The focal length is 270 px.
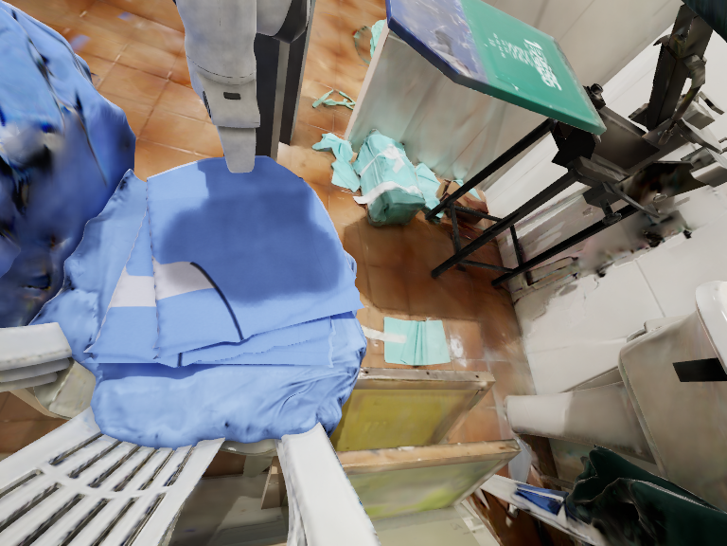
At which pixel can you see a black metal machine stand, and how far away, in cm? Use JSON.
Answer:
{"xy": [625, 172], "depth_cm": 91.3}

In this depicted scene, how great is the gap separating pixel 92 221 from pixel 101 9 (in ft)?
5.587

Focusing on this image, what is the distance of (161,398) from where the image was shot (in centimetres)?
37.5

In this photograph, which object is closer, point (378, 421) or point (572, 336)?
point (378, 421)

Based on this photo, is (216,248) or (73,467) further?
(216,248)

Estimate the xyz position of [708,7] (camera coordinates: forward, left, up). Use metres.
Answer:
(0.521, -0.670, 0.515)

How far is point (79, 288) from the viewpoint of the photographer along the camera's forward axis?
0.402 metres

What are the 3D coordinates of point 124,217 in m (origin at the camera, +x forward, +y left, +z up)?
(0.464, 0.413, 0.096)

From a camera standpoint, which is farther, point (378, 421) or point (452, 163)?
point (452, 163)

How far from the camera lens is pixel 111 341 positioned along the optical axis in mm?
357

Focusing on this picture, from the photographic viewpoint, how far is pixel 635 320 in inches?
39.55

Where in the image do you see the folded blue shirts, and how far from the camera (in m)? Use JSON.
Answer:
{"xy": [238, 272], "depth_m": 0.442}

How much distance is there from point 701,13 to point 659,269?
764mm

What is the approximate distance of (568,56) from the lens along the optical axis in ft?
3.674

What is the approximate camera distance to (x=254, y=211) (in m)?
0.491

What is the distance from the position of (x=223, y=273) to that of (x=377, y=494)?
0.542 m

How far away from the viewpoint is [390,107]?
1308mm

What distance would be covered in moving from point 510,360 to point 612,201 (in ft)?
2.678

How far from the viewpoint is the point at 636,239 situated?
103.6 centimetres
